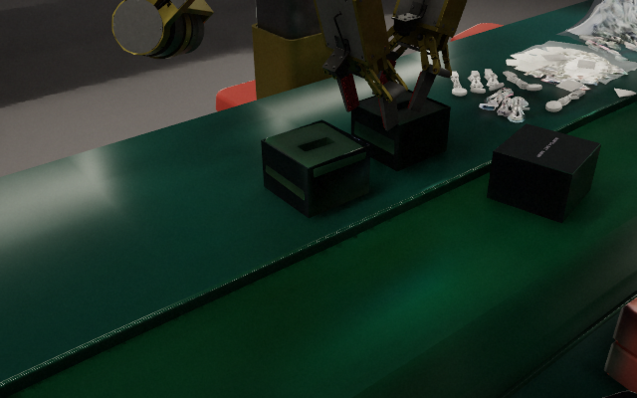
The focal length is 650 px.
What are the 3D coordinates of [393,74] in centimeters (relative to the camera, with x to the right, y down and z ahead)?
(10.1, -16.8, 87.9)

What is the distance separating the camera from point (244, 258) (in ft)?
2.588

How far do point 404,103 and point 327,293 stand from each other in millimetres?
381

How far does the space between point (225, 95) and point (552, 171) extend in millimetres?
1289

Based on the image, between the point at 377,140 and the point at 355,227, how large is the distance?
7.32 inches

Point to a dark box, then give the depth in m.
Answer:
(317,190), 0.848 m

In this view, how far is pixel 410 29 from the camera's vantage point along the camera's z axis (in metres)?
0.919

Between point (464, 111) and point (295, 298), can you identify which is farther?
point (464, 111)

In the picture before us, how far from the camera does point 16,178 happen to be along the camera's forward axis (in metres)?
0.962

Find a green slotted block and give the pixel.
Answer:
[327,145]

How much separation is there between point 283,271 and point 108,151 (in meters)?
0.410

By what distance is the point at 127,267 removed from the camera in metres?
0.776

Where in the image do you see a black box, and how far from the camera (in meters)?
(530, 175), 0.868 meters

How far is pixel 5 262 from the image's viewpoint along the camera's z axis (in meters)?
0.788

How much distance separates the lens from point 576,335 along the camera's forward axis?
27.13 inches

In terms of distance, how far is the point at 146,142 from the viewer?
3.470ft

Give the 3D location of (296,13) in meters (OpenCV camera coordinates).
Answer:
(-0.042, -0.350, 1.234)

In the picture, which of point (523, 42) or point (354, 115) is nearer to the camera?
point (354, 115)

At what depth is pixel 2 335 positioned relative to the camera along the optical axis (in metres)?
0.679
